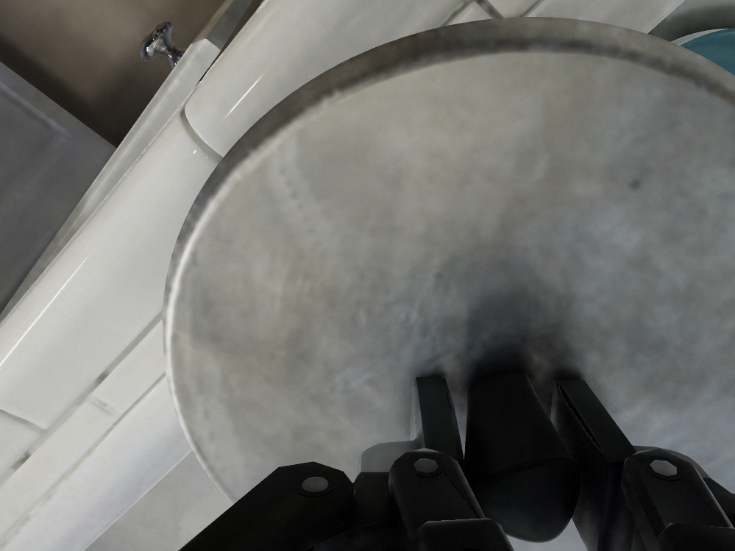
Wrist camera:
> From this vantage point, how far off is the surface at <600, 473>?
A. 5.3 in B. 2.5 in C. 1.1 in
A
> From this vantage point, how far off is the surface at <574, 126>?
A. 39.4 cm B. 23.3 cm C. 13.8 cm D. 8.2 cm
C
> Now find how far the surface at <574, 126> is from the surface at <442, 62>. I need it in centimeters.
2.7 cm
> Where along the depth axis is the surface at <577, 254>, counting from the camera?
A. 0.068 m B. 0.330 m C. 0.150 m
C
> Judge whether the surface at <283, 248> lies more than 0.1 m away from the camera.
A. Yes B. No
A
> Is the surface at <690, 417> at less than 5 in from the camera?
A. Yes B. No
B
